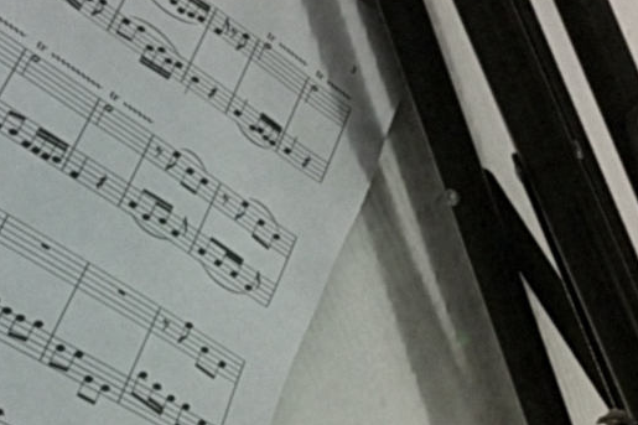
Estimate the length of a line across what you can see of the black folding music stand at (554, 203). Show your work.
Real span ≈ 4.7 cm
Edges: (459, 236), (608, 185)
Span in pixels = √((608 − 459)² + (236 − 185)²) = 157 px
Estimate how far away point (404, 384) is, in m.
0.289
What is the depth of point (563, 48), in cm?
34.4
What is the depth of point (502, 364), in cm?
31.0
